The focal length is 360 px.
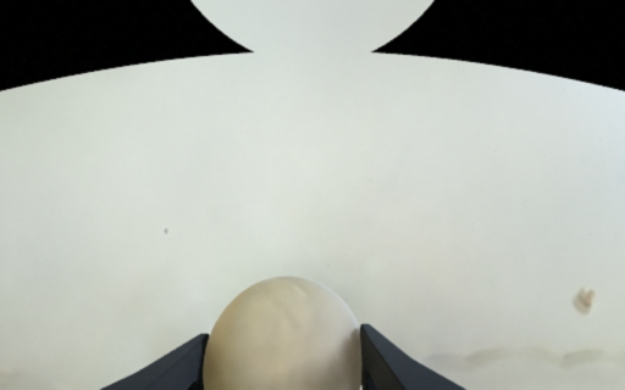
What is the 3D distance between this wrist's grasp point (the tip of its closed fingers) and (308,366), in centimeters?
2.1

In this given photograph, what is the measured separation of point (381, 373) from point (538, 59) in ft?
0.28

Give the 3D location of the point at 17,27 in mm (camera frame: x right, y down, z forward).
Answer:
(-13, -7, 16)

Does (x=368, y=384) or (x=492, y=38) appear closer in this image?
(x=492, y=38)

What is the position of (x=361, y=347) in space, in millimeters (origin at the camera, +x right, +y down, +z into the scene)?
(16, 48, 114)

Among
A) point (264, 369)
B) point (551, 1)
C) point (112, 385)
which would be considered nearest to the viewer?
point (551, 1)

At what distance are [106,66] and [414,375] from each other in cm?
7.9

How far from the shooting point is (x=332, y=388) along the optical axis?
103mm

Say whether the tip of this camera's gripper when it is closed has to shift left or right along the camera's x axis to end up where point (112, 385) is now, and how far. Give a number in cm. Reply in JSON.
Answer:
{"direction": "left", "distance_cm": 3.4}

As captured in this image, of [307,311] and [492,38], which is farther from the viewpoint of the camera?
[307,311]

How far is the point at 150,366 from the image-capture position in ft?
0.29

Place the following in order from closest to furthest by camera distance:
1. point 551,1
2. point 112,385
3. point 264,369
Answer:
point 551,1
point 112,385
point 264,369

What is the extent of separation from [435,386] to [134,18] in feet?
0.25

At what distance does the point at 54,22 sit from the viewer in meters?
0.02

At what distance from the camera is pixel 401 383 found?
71 mm

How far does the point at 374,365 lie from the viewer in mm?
94

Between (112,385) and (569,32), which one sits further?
(112,385)

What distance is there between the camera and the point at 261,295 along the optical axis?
0.368 feet

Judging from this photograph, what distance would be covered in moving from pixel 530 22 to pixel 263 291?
10.8 cm

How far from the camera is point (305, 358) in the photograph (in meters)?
0.10

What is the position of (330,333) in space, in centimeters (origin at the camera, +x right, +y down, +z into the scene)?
(0.5, 4.1, 10.8)

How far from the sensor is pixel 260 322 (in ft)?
0.34

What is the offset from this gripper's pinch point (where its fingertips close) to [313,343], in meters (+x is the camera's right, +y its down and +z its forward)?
(0.009, -0.007, -0.016)

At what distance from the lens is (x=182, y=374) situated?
0.310 ft
